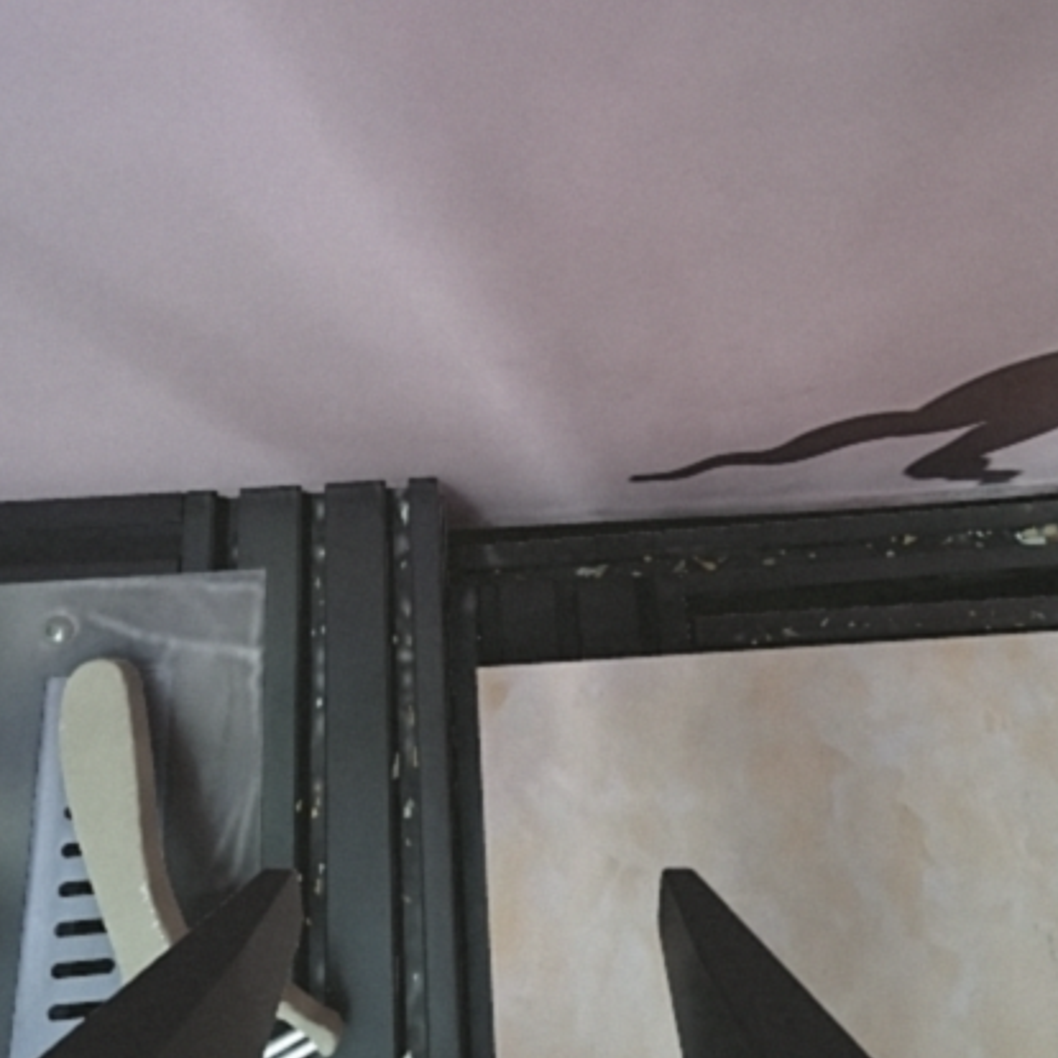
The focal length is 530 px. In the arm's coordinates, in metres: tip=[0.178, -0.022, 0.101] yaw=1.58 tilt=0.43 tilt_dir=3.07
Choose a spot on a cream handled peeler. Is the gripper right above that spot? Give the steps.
Cream handled peeler: pixel (118, 854)
Going straight down, the gripper lands at: (491, 756)
Error right in the image: about -0.101 m
Error up in the image: about -0.021 m
Image right, in the arm's axes = (cos(yaw), sin(yaw)) = (cos(1.58), sin(1.58)) = (-0.009, 1.000)
Image up, in the arm's axes = (-sin(yaw), cos(yaw)) = (-1.000, -0.009)
Move = error right * image right + error up * image up = -0.101 * (-0.009, 1.000) + (-0.021) * (-1.000, -0.009) = (0.022, -0.101) m
Goal = tip + move = (0.178, -0.022) + (0.022, -0.101) = (0.200, -0.123) m
Length of the move = sqrt(0.022^2 + (-0.101)^2) = 0.103 m
Lined up (within 0.02 m)? 0.103 >= 0.02, so no
